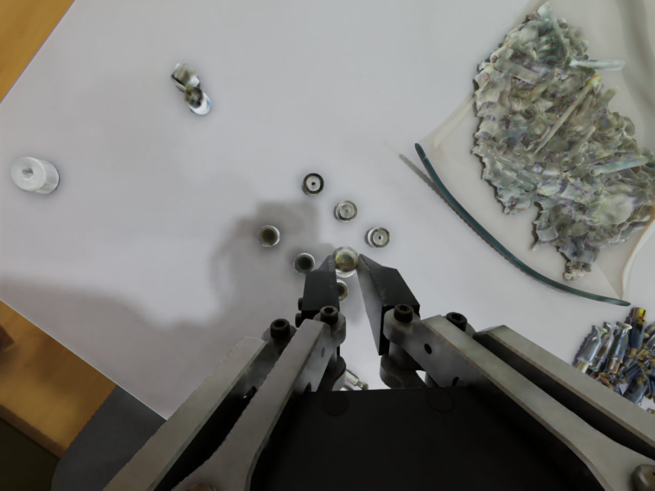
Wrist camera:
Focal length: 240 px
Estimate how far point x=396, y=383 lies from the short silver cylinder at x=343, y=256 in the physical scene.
about 7.4cm
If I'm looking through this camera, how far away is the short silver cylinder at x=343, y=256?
about 13.5cm
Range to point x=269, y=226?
about 17.1cm
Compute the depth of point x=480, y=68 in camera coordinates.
about 17.6cm
